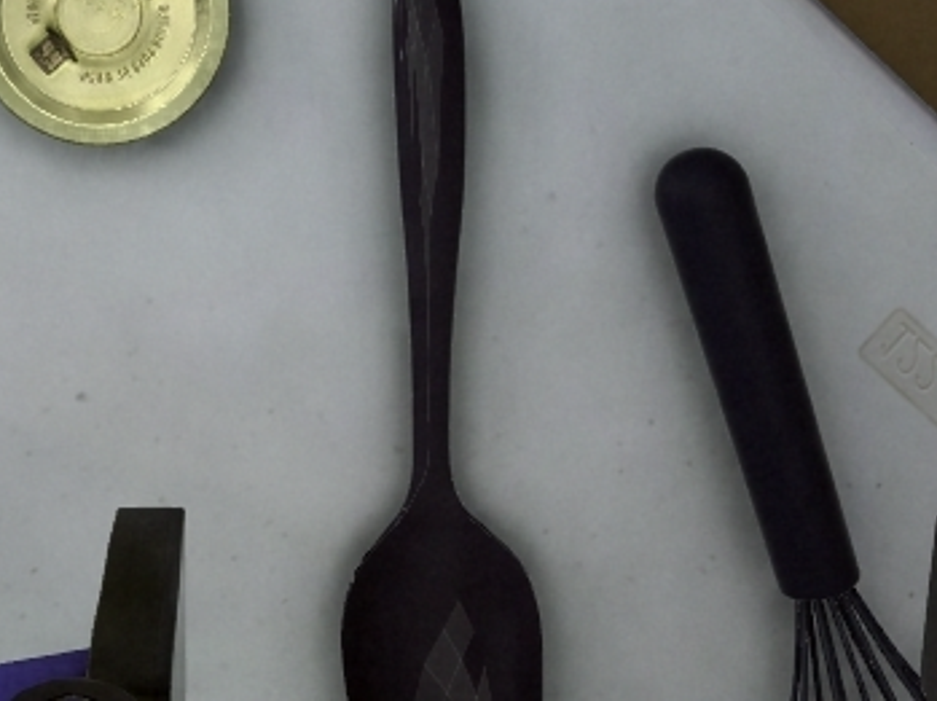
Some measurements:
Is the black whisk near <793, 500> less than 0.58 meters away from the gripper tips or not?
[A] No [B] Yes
B
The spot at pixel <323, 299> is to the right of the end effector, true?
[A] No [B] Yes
A
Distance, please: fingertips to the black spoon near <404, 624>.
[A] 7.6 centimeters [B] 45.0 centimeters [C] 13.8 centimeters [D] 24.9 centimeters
D
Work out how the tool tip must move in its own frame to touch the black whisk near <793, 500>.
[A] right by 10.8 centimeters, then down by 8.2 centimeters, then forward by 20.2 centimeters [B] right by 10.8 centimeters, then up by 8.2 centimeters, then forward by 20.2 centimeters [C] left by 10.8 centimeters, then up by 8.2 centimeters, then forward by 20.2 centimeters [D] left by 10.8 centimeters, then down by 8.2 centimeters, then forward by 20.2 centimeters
A
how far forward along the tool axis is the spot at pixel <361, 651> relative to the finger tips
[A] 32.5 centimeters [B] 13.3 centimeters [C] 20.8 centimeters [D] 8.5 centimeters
C
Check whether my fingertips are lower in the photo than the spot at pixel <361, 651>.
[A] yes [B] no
B
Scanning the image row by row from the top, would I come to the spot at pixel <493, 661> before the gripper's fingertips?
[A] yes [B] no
B
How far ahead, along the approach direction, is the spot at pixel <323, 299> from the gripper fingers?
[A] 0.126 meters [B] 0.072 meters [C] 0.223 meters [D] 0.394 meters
C
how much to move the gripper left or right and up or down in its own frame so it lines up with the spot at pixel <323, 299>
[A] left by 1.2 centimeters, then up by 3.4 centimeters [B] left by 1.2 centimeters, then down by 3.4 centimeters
B
